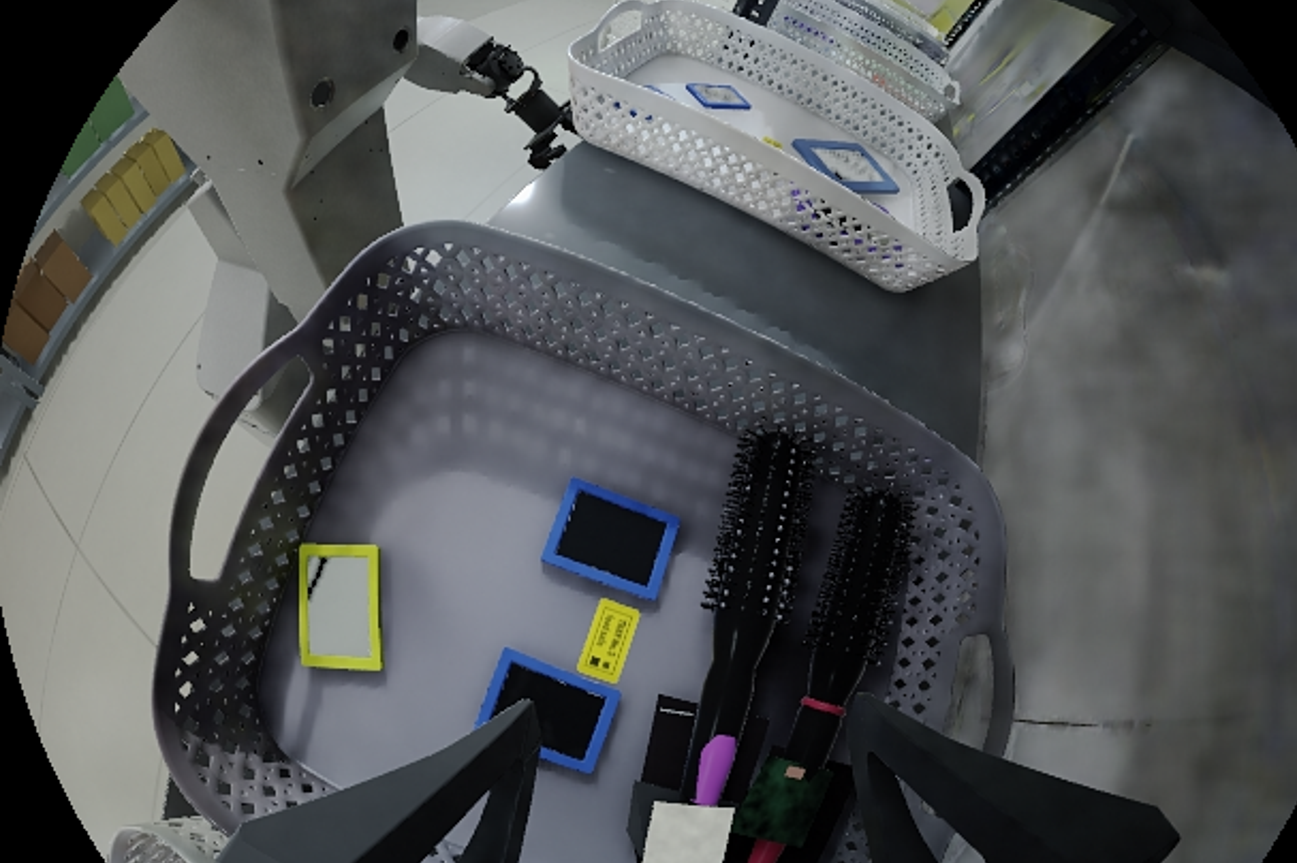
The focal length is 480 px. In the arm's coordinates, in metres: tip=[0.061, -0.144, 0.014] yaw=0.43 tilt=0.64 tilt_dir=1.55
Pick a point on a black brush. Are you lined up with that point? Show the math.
Black brush: at (787, 787)
Where the gripper would land if lowered vertically: (617, 675)
Error right in the image ≈ 0.069 m
Error up in the image ≈ -0.053 m
Image right, in the arm's axes = (cos(yaw), sin(yaw)) = (cos(0.43), sin(0.43)) = (0.909, 0.417)
Image up, in the arm's axes = (-sin(yaw), cos(yaw)) = (-0.417, 0.909)
Move = error right × image right + error up × image up = 0.069 × (0.909, 0.417) + (-0.053) × (-0.417, 0.909) = (0.085, -0.019) m
Goal = tip + move = (0.061, -0.144) + (0.085, -0.019) = (0.146, -0.163) m
Distance to move = √(0.085² + (-0.019)²) = 0.087 m
Lined up (within 0.02 m)? 0.087 ≥ 0.02, so no
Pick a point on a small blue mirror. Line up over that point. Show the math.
Small blue mirror: at (631, 550)
Where the gripper would land if lowered vertically: (617, 675)
Error right in the image ≈ 0.004 m
Error up in the image ≈ 0.057 m
Image right, in the arm's axes = (cos(yaw), sin(yaw)) = (cos(0.43), sin(0.43)) = (0.909, 0.417)
Image up, in the arm's axes = (-sin(yaw), cos(yaw)) = (-0.417, 0.909)
Move = error right × image right + error up × image up = 0.004 × (0.909, 0.417) + 0.057 × (-0.417, 0.909) = (-0.020, 0.053) m
Goal = tip + move = (0.061, -0.144) + (-0.020, 0.053) = (0.041, -0.091) m
Distance to move = √((-0.020)² + 0.053²) = 0.057 m
Lined up before the move (within 0.02 m)? 0.057 ≥ 0.02, so no
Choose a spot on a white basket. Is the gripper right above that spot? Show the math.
White basket: at (725, 152)
Where the gripper would land if lowered vertically: (617, 675)
Error right in the image ≈ 0.043 m
Error up in the image ≈ 0.304 m
Image right, in the arm's axes = (cos(yaw), sin(yaw)) = (cos(0.43), sin(0.43)) = (0.909, 0.417)
Image up, in the arm's axes = (-sin(yaw), cos(yaw)) = (-0.417, 0.909)
Move = error right × image right + error up × image up = 0.043 × (0.909, 0.417) + 0.304 × (-0.417, 0.909) = (-0.088, 0.294) m
Goal = tip + move = (0.061, -0.144) + (-0.088, 0.294) = (-0.027, 0.150) m
Distance to move = √((-0.088)² + 0.294²) = 0.307 m
Lined up (within 0.02 m)? 0.307 ≥ 0.02, so no
